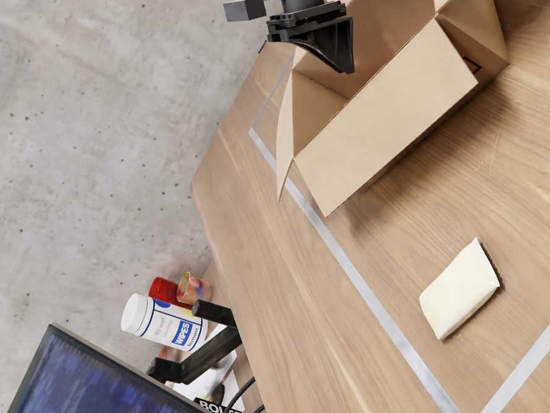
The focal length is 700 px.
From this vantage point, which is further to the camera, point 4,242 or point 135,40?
point 4,242

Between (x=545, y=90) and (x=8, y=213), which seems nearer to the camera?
(x=545, y=90)

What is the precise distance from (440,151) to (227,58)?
94.8 cm

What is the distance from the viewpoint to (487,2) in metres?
0.966

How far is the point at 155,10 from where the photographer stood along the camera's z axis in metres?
1.697

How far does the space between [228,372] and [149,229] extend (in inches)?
19.65

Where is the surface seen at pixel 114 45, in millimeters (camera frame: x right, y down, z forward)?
(-394, -394, 1709)

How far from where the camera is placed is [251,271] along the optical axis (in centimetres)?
133.9

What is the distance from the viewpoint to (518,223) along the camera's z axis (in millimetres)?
785

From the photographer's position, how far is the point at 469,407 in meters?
0.743

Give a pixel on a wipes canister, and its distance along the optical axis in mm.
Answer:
(171, 330), 1806 mm

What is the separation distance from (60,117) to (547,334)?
1379 mm

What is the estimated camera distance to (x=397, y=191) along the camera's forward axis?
1.016 m

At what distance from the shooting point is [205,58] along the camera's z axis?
177.6 centimetres

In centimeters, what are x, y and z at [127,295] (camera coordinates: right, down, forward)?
(-42.9, 25.8, 201.4)

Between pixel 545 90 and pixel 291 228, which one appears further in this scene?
pixel 291 228

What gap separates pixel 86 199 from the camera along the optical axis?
6.101 ft

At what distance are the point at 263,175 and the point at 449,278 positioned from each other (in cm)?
70.8
